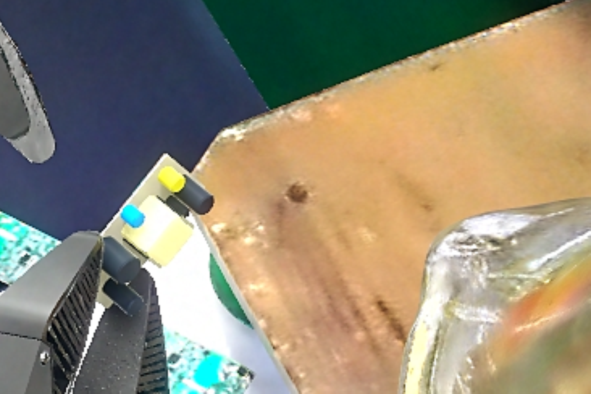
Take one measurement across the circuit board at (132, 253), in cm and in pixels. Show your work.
Real span ≈ 5.9 cm
Endpoints: (98, 302), (190, 172)
Span in pixels = √((190 - 98)² + (302 - 172)²) = 159 px
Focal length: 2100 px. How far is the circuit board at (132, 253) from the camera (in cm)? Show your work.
Depth = focal length · real span / span in pixels = 2100 · 5.9 / 159 = 77.9 cm
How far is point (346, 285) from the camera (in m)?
0.94
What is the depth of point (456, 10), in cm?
115.4
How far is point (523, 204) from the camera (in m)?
0.97
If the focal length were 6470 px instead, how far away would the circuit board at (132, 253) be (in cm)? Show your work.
Depth = focal length · real span / span in pixels = 6470 · 5.9 / 159 = 240.1 cm
